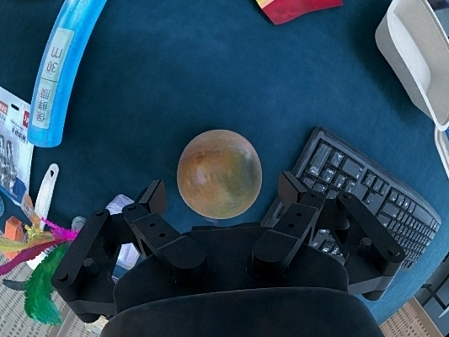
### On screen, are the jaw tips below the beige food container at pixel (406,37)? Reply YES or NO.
YES

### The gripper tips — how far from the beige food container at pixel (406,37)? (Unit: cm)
31.9 centimetres

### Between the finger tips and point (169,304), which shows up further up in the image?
the finger tips

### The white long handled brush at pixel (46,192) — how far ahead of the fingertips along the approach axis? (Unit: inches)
1.7 inches

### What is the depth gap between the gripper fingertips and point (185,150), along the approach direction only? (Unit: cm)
1.8 centimetres

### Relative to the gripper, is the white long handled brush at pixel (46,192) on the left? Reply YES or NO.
YES

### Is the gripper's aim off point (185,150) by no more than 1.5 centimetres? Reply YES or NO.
NO

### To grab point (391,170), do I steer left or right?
right

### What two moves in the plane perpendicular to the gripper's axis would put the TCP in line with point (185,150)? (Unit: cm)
2.9 centimetres to the left; 2.3 centimetres up

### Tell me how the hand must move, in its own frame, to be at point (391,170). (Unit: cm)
24.5 centimetres to the right; 1.8 centimetres down; 5.8 centimetres forward

